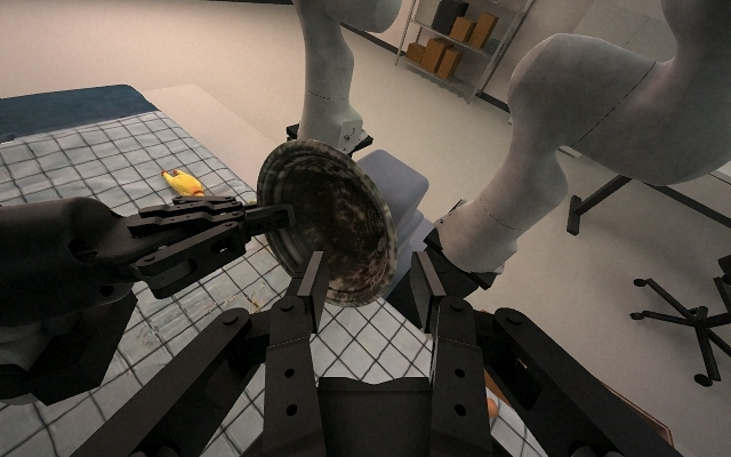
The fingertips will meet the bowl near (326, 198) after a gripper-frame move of 0.038m to the left, 0.008m up and 0.098m forward.
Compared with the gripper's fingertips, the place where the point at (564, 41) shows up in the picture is higher.
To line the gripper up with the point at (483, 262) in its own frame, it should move 0.246m to the right and 0.205m down.
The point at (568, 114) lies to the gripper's right.
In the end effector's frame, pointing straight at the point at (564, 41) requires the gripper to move up.
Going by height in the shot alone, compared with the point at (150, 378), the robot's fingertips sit higher.
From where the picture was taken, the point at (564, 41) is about 0.290m away.
